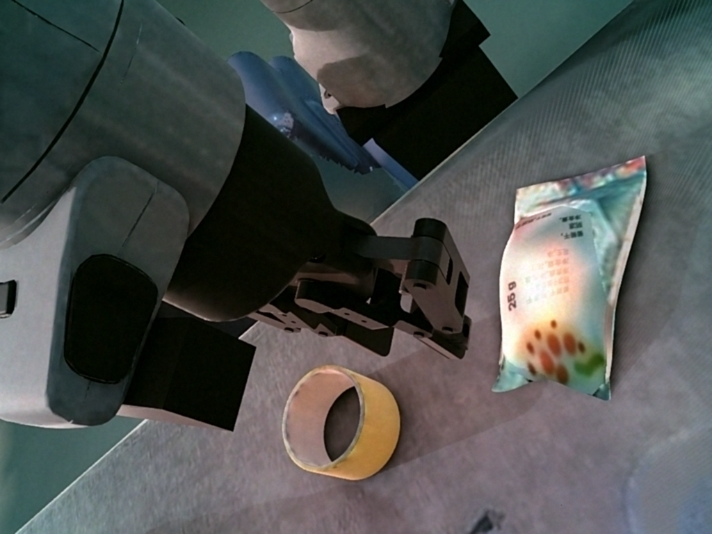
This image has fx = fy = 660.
Question: Could you estimate how far the yellow tape roll seen at [377, 417] is from the camera, in cm?
Answer: 52.3 cm

Question: what's the real distance pixel [559, 199] to the yellow tape roll seen at [377, 417]
Give it in cm.
Answer: 22.5 cm

Question: Find the depth of the white snack bag seen at [546, 250]. Give it in cm.
Answer: 49.4 cm

Question: Tell me the distance from the viewpoint to pixel [313, 318]. Give it in cm.
Answer: 30.4 cm

Question: Pixel [106, 170] vs pixel [559, 199]: is the first one farther from the camera?
Answer: no

